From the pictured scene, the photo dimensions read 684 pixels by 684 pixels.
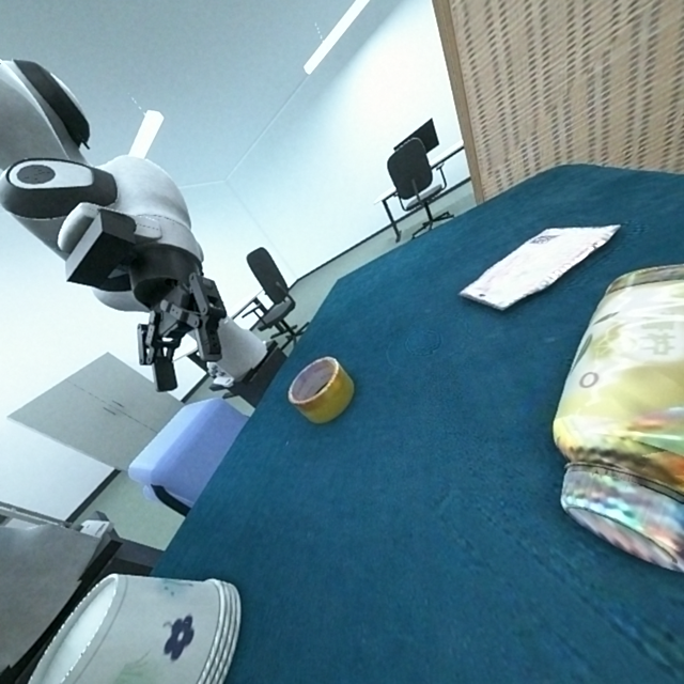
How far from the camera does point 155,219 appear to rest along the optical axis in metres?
0.273

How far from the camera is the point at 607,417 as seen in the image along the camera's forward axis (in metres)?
0.112

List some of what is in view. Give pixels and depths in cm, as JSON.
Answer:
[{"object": "white paper cup", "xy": [214, 666], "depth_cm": 15.8}, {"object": "yellow tape roll", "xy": [298, 390], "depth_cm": 34.5}]

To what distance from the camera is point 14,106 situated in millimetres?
297

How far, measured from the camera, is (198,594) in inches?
6.92

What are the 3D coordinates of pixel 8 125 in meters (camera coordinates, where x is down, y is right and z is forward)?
(-0.302, -0.467, 0.298)

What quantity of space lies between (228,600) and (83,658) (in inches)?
3.62

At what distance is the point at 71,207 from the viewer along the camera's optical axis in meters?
0.248

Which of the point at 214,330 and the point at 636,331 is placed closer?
the point at 636,331

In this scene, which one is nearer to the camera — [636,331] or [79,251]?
[636,331]

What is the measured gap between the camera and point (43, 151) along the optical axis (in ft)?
1.076

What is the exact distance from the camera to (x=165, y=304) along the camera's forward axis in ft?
0.836

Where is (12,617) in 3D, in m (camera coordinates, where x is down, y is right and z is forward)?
(0.351, -0.420, 0.272)

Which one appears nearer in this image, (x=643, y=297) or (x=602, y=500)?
(x=602, y=500)

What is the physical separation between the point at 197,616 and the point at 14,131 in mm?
637

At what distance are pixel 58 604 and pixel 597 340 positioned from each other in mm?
689

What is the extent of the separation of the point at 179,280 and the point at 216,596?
0.319 meters

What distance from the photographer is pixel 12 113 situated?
0.975 feet
